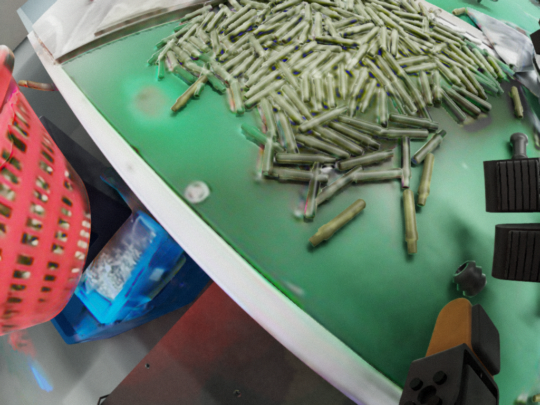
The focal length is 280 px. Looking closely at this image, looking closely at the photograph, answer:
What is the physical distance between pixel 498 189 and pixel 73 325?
1.03 m

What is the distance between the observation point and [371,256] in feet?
0.42

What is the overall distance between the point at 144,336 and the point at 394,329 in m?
0.92

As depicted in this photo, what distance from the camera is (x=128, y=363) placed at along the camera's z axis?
2.521 ft

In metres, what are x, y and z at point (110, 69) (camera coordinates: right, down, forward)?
(-0.150, -0.125, 0.212)

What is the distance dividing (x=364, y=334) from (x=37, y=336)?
4.600ft

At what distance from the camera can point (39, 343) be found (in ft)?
2.69

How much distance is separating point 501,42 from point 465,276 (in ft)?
0.70

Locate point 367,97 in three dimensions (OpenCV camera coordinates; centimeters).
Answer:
(5.8, -6.3, 15.3)

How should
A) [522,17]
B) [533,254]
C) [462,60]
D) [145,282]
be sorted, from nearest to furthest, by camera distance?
1. [533,254]
2. [462,60]
3. [522,17]
4. [145,282]

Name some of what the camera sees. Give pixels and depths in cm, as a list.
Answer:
- olive pin [427,170]: 13.1 cm
- ribbed rubber bushing [467,280]: 10.3 cm

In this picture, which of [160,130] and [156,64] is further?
[156,64]

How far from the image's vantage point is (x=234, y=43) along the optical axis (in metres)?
0.19

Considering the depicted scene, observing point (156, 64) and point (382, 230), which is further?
point (156, 64)

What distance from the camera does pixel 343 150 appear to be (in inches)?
5.64

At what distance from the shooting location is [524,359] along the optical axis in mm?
91

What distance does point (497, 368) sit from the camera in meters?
0.06

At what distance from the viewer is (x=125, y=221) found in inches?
27.98
